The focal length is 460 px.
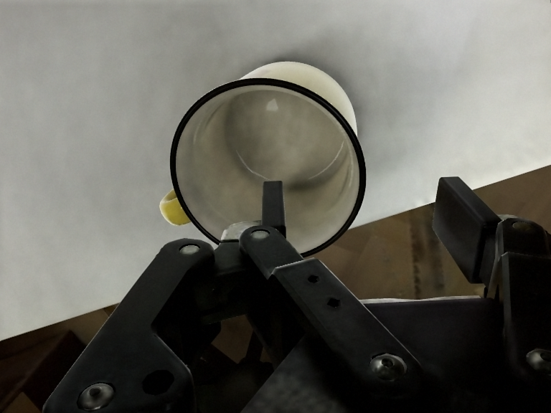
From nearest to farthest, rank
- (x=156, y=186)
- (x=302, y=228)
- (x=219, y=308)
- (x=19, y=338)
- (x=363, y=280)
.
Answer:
1. (x=219, y=308)
2. (x=302, y=228)
3. (x=156, y=186)
4. (x=363, y=280)
5. (x=19, y=338)

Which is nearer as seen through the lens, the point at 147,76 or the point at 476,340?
the point at 476,340

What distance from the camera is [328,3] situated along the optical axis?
0.265 m

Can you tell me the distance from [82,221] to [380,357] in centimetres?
33.4

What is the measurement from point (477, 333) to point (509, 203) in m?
1.093

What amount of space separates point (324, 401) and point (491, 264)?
77 millimetres

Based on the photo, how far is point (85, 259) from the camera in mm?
380

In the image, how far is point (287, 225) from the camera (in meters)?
0.263

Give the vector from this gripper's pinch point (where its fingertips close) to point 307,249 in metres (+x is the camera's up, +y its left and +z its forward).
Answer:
(-0.025, 0.014, 0.066)

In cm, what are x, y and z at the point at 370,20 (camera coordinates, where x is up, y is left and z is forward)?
(10.7, -5.4, 26.5)

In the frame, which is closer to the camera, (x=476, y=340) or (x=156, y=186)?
(x=476, y=340)

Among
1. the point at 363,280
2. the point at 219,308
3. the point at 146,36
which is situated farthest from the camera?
the point at 363,280

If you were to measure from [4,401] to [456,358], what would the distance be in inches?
56.43

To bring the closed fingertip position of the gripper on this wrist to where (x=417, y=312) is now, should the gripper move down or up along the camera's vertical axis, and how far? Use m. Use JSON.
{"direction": "down", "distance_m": 0.025}

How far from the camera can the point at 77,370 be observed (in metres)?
0.083

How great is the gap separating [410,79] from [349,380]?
23.5 cm

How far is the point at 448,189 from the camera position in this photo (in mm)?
156

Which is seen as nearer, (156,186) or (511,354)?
(511,354)

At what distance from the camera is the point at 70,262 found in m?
0.384

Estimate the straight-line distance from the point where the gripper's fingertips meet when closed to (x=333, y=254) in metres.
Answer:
1.039

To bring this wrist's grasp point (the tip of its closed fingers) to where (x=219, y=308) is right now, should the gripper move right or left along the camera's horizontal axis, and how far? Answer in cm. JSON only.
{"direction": "left", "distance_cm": 4.6}

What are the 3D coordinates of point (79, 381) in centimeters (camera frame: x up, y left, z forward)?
(-3.0, 3.4, 8.0)

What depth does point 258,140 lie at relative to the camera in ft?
0.975

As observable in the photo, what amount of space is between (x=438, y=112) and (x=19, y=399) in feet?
4.220

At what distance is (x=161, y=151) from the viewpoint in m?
0.325

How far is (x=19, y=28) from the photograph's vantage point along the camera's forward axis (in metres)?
0.302

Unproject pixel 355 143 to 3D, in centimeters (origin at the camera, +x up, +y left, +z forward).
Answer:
(2.8, -3.6, 20.9)
